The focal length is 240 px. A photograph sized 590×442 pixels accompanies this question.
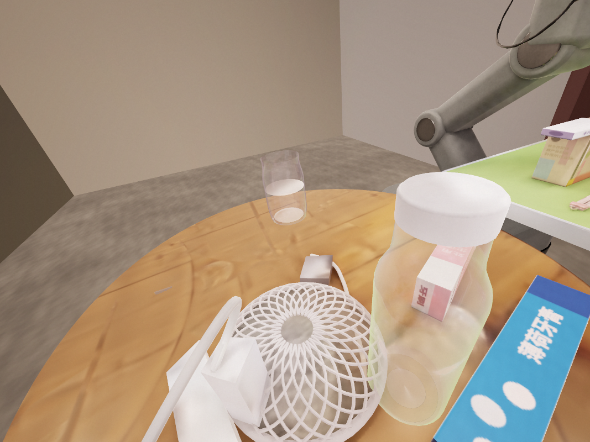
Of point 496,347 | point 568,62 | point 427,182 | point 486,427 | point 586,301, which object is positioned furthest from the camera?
point 568,62

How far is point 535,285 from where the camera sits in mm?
249

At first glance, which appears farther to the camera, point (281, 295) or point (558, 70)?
point (558, 70)

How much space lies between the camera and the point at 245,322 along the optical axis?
10.57 inches

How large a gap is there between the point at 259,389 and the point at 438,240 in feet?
0.59

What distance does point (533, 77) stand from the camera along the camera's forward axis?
69.7 cm

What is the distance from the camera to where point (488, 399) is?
17.4 centimetres

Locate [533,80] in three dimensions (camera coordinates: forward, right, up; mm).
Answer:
(728, 705, 417)

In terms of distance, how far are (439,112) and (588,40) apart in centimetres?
42.5

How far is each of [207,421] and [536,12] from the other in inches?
43.41

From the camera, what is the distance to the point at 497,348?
0.664ft

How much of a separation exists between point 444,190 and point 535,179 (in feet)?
2.06

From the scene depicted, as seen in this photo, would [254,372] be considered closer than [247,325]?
Yes

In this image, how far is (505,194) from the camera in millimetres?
115

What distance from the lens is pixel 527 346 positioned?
0.660 ft

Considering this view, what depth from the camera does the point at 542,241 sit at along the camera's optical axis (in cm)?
96.1

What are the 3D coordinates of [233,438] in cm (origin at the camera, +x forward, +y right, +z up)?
(19.3, -4.9, -17.3)
